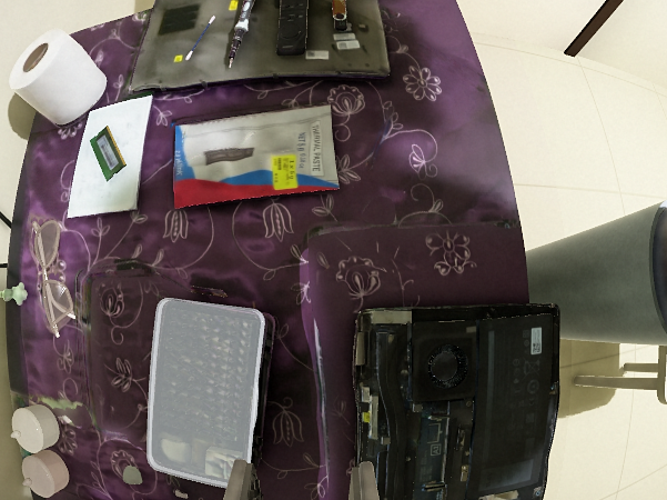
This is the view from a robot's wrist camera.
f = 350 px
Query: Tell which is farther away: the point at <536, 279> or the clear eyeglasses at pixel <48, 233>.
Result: The point at <536, 279> is the farther one.
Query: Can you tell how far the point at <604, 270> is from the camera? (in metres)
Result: About 0.337 m from the camera.
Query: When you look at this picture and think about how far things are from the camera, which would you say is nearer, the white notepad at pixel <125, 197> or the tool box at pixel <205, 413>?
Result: the tool box
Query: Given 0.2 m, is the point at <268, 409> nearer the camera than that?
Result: no
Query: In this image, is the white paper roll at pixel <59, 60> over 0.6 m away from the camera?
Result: no
